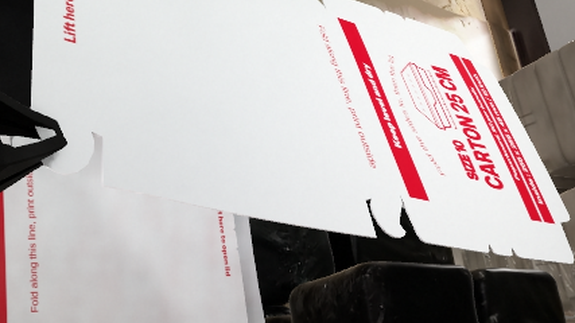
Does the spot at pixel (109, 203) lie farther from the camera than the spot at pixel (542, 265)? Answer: No.
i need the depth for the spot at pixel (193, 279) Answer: ~0.995 m.
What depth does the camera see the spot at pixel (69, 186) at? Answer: ~0.919 m.
